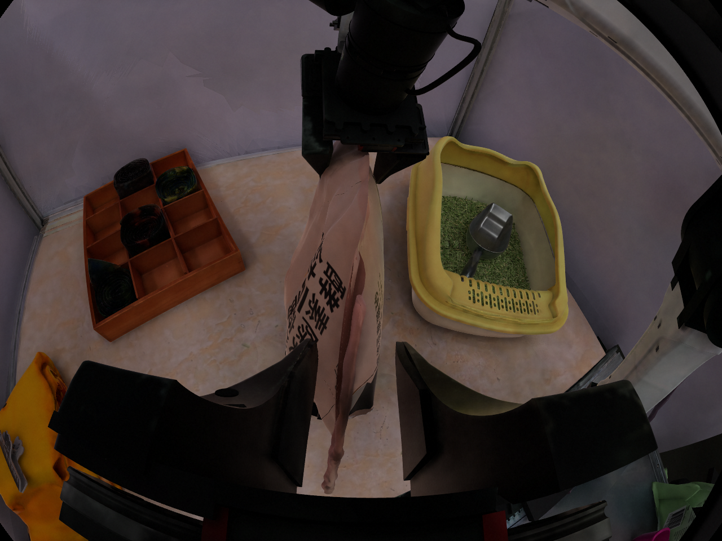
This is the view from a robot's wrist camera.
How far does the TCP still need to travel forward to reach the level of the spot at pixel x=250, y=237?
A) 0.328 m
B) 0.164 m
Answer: A
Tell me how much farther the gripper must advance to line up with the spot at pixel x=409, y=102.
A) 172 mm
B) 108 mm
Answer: A
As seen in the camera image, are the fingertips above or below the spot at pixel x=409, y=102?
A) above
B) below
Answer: B
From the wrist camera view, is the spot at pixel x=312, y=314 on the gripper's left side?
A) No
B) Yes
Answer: B
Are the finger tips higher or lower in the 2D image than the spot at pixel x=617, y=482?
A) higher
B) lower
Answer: A
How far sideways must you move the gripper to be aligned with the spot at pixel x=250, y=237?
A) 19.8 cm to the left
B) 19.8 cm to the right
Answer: A
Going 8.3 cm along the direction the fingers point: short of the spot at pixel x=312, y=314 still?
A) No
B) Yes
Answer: A
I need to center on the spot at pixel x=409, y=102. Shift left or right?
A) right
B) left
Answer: A
